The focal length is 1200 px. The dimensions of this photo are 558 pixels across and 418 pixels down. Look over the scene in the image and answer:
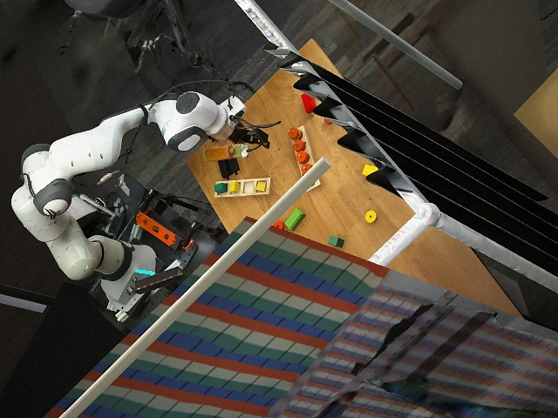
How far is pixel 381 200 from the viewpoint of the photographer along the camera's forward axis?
3502 millimetres

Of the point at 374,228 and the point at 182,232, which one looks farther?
the point at 182,232

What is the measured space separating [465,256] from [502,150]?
1.085 m

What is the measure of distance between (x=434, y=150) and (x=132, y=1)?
2.223 metres

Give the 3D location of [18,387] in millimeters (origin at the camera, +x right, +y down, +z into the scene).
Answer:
(-860, 592, 3962)

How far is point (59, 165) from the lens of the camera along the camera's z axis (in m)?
3.220

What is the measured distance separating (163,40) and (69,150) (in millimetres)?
2260

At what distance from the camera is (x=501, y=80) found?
4.371 m

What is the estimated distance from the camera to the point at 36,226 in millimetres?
3373

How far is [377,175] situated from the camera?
92.18 inches

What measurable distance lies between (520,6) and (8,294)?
2.104 metres

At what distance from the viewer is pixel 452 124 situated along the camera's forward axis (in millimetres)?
4437

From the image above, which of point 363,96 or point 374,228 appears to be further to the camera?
point 374,228

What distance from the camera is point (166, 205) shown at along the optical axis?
3913 millimetres

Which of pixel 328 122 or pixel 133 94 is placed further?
pixel 133 94

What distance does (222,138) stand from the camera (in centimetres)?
338.2

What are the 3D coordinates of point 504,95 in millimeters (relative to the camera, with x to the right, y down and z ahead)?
(818, -413, 4350)

